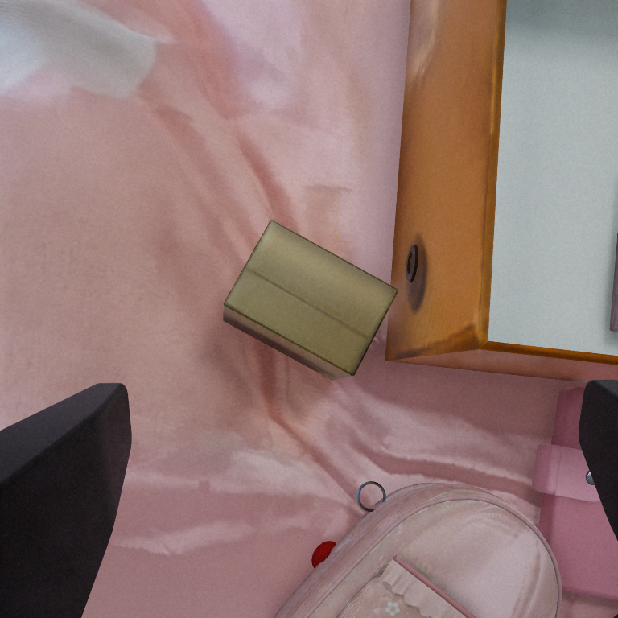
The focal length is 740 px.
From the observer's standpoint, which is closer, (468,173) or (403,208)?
(468,173)

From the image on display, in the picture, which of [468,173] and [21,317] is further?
[21,317]

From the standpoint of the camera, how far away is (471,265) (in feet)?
0.803

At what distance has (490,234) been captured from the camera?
236 mm

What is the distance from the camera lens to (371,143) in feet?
1.177

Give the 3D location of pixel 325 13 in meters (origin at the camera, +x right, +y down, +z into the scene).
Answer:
(0.008, -0.143, 0.358)

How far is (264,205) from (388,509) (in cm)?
14.9

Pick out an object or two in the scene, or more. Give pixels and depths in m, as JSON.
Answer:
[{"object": "gold small box", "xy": [328, 296], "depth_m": 0.291}]

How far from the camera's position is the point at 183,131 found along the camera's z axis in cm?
33.4

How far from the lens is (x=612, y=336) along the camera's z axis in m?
0.357

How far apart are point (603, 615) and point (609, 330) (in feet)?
0.435

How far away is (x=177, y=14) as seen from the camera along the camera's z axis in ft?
1.034

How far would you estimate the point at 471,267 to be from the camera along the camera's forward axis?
0.244m

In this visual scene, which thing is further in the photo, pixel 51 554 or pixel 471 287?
pixel 471 287

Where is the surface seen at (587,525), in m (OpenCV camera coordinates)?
(0.125, 0.097, 0.330)

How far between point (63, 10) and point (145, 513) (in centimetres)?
21.1

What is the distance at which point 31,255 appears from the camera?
301 millimetres

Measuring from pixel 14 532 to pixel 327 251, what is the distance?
0.747ft
